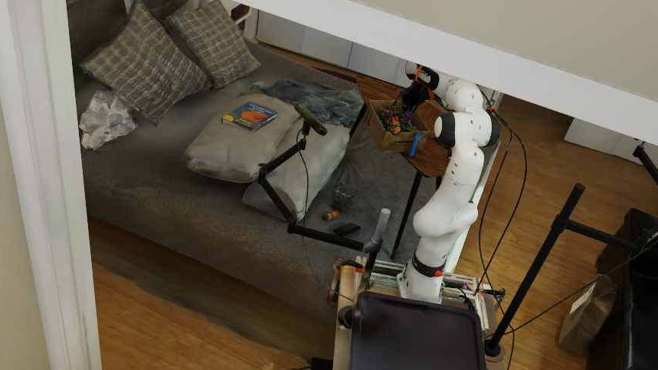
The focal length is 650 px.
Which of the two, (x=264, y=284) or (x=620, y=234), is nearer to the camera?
(x=264, y=284)

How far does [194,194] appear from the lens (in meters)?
3.04

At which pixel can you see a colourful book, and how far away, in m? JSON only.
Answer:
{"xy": [244, 119], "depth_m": 3.112}

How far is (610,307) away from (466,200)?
1482 mm

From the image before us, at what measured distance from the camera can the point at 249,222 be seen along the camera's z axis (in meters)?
2.96

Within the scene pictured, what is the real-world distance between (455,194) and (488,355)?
61.8 cm

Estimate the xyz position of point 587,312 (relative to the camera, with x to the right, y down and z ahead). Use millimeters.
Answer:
(1281, 635, 3253)

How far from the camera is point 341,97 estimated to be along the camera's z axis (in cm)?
377.2

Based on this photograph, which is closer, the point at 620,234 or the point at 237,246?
the point at 237,246

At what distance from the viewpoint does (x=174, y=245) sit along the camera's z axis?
3102mm

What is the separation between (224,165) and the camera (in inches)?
114.89

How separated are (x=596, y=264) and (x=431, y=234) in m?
2.14

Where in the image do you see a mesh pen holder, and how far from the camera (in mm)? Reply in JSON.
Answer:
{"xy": [342, 207], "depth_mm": 3161}

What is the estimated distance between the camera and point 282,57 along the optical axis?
4195mm

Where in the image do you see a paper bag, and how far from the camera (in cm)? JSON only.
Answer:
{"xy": [588, 309], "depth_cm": 323.9}

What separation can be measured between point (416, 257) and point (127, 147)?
5.348 ft

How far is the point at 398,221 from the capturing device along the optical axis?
125.78 inches

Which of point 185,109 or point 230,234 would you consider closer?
point 230,234

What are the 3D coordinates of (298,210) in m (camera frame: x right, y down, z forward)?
(-0.136, 0.112, 2.888)

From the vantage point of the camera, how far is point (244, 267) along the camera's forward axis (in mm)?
2988
